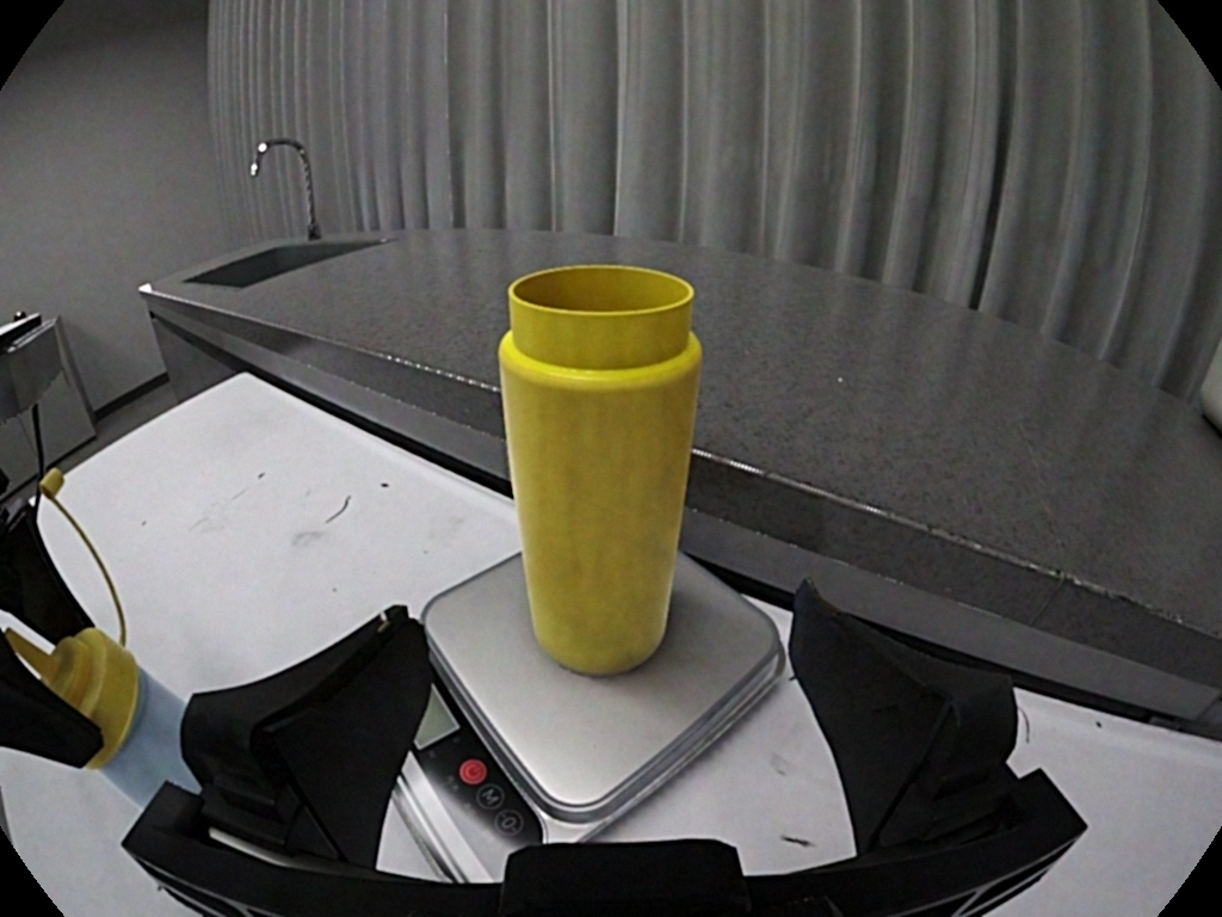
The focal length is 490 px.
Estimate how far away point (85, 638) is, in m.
0.114
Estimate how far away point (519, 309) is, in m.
0.128
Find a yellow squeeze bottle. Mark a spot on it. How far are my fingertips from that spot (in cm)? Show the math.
Where the fingertips would meet: at (605, 633), depth ≈ 12.5 cm
Yellow squeeze bottle: at (597, 333), depth ≈ 12.1 cm
Forward = object depth - fingertip depth = 12.1 - 12.5 = -0.4 cm
Right of the fingertips ≈ -0.2 cm
Down from the fingertips ≈ -7.8 cm
Straight-line distance = sqrt(forward^2 + right^2 + down^2) = sqrt((-0.4)^2 + (-0.2)^2 + (-7.8)^2) = 7.8 cm
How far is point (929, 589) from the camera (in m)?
0.211
